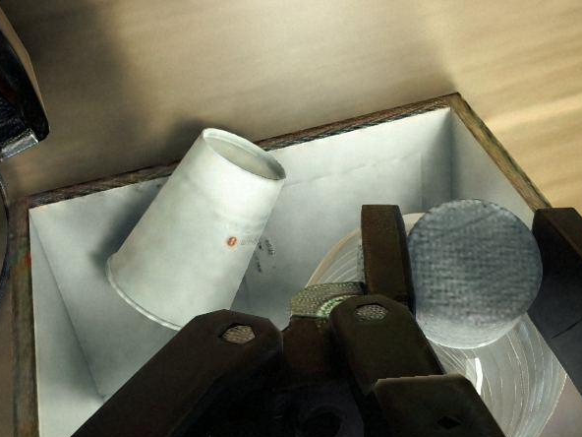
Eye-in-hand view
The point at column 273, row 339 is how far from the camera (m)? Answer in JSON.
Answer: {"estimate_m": 0.118}
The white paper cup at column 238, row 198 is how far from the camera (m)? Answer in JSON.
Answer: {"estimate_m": 0.536}
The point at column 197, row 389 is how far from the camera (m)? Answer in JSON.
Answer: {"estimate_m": 0.107}
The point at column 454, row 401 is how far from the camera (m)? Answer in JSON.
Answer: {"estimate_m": 0.100}
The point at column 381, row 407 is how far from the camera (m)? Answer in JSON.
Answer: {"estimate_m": 0.100}
